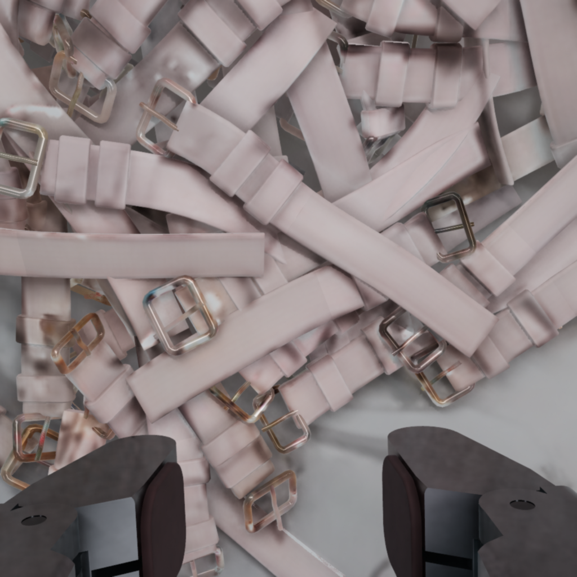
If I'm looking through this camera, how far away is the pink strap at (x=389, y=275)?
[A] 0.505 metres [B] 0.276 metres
B
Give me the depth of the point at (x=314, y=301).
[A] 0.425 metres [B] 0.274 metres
B
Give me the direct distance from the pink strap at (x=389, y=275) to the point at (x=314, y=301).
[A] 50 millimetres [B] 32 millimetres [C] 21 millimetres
B
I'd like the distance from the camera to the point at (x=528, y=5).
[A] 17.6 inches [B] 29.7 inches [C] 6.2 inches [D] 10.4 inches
D
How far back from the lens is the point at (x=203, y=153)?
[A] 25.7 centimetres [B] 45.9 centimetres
A
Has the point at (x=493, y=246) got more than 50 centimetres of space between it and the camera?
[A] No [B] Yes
A
